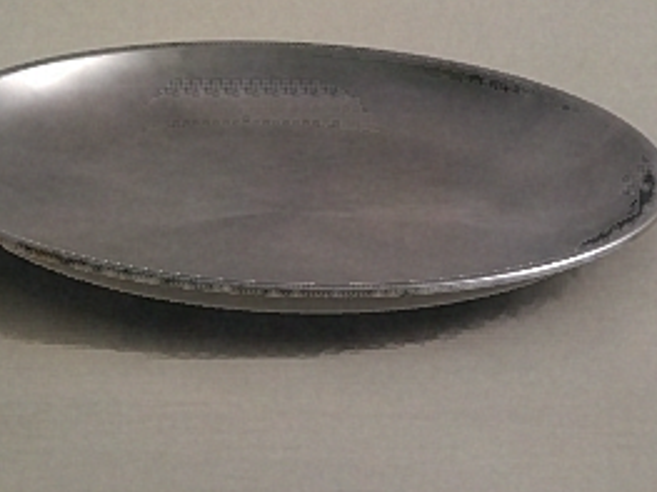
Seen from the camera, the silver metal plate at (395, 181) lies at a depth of 113.8 cm.
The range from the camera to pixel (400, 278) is 106.6 cm.
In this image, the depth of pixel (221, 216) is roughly 110.4 cm.
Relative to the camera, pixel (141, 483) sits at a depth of 93.6 cm.
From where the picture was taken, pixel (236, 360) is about 100.9 cm away.
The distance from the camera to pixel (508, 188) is 113.6 cm.
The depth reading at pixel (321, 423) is 97.4 cm.
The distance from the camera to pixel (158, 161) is 114.4 cm.
